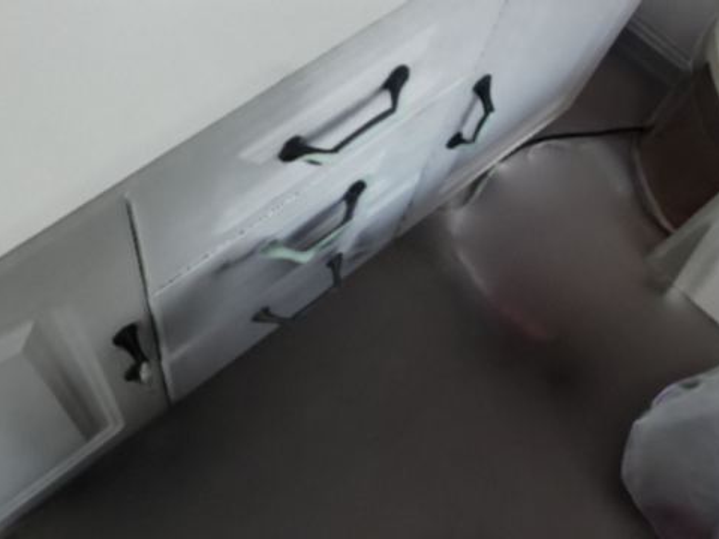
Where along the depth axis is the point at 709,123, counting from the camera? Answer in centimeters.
117.2 centimetres.
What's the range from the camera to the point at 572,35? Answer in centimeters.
102.8 centimetres.
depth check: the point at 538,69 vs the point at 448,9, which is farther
The point at 538,69.
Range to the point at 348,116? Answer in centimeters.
69.8 centimetres.
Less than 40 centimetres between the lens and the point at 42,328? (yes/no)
No.
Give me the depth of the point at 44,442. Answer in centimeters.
81.5 centimetres.
